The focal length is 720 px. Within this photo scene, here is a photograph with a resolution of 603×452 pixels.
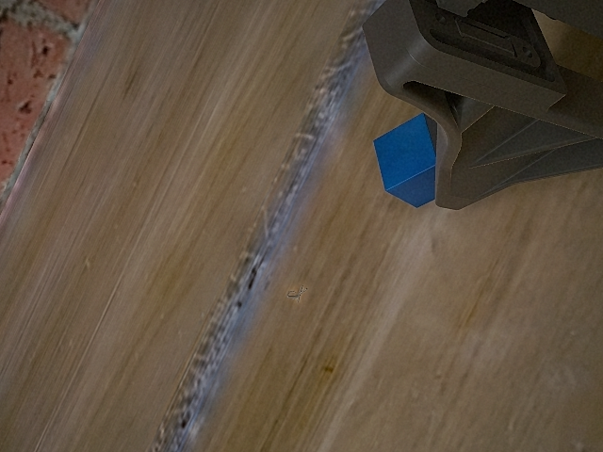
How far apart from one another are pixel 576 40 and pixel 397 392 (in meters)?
0.156

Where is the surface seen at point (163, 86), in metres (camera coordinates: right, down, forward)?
(-0.087, -0.089, 0.457)

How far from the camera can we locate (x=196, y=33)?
44.9 centimetres

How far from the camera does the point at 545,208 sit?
0.894 ft

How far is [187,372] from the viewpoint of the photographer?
37.5 centimetres

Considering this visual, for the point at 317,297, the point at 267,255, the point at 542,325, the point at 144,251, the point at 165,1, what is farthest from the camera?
the point at 165,1

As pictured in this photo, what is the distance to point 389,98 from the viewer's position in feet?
1.101

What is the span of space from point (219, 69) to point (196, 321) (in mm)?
150

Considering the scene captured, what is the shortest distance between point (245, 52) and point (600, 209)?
228 millimetres

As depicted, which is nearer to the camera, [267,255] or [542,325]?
[542,325]

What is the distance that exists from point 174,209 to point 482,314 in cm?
20.4

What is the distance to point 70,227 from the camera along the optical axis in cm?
48.4

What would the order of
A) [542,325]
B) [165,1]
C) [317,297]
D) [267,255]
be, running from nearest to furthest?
1. [542,325]
2. [317,297]
3. [267,255]
4. [165,1]

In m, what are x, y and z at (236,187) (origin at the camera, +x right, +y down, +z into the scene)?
(-0.035, -0.020, 0.388)

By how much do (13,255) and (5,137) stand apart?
8.7 cm

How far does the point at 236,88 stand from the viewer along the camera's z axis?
1.344 ft

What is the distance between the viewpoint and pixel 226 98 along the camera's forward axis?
1.355 feet

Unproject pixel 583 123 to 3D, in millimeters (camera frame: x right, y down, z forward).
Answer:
(76, -28, 195)

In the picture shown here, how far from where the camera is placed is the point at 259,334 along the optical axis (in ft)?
1.145

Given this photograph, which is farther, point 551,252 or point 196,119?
point 196,119

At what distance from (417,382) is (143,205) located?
0.720ft

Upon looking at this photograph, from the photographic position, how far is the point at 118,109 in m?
0.484
